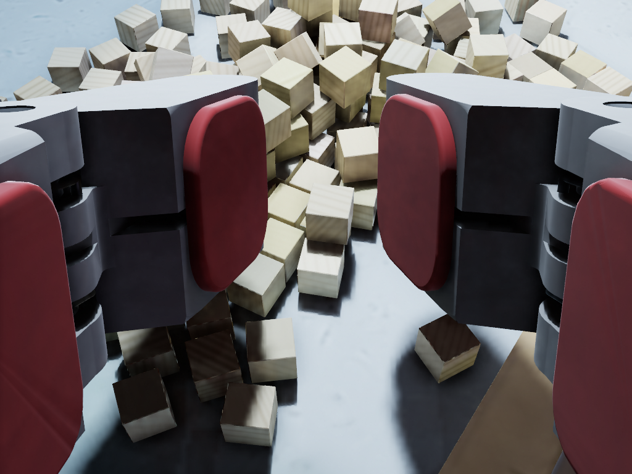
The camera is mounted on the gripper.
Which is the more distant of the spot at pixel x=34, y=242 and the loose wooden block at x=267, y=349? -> The loose wooden block at x=267, y=349.
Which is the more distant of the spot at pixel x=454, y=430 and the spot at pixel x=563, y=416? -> The spot at pixel x=454, y=430.
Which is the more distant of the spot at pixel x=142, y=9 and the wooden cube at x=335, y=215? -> The spot at pixel x=142, y=9.
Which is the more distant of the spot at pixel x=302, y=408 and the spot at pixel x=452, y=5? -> The spot at pixel x=452, y=5.
